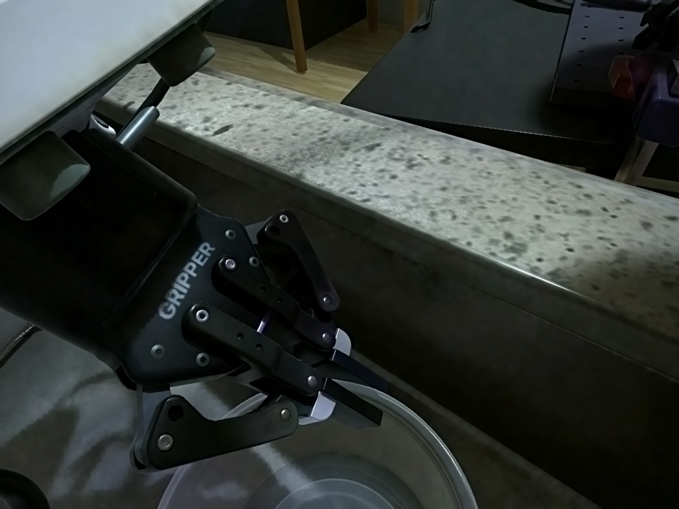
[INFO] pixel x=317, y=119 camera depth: 27.9 centimeters
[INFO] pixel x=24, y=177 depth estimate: 8.4 centimeters
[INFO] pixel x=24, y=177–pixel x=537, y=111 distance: 28.8 centimeters
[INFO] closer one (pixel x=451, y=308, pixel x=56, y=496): Pixel x=451, y=308
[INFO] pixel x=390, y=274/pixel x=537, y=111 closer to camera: Pixel x=390, y=274
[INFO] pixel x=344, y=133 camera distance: 26.3 centimeters
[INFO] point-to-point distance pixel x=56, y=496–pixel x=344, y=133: 30.6 centimeters
